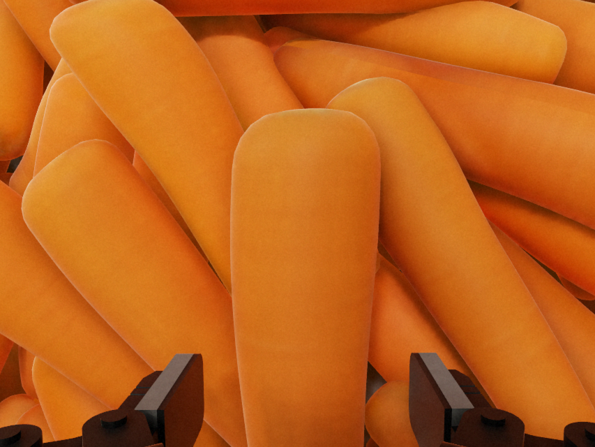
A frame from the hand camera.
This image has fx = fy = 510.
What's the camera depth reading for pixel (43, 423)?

229 mm.

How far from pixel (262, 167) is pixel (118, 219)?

58 mm.

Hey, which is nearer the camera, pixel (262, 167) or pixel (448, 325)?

Pixel (262, 167).

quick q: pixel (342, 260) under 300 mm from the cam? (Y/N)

Y.

